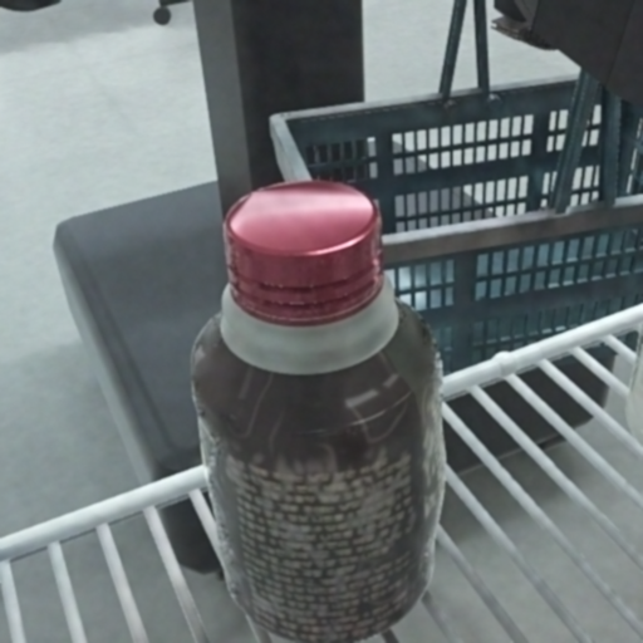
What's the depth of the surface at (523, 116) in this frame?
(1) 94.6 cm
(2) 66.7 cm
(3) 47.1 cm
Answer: (2)
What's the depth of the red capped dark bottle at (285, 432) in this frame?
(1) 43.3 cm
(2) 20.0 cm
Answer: (2)
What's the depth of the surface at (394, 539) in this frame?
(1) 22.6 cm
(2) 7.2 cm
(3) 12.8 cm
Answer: (1)
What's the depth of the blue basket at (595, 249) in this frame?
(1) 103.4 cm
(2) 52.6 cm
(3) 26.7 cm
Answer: (2)
